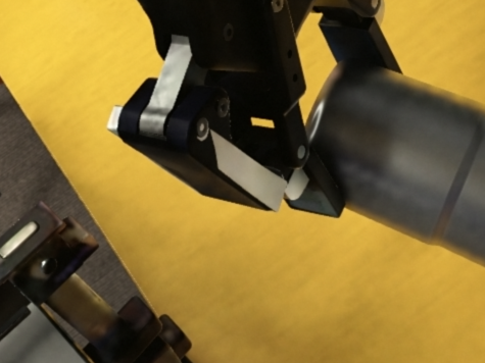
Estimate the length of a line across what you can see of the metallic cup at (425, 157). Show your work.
Real size ≈ 5.3 cm
Edges: (392, 229), (455, 93)
Size in pixels = √((455 - 392)² + (229 - 93)²) = 150 px
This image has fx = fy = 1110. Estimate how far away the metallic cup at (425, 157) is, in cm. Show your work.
Depth = focal length × real size / size in pixels = 1110 × 5.3 / 150 = 39.2 cm
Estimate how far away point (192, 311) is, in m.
0.617
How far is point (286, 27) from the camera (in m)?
0.345
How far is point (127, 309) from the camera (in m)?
0.483
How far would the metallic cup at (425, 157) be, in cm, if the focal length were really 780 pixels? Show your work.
Depth = focal length × real size / size in pixels = 780 × 5.3 / 150 = 27.6 cm
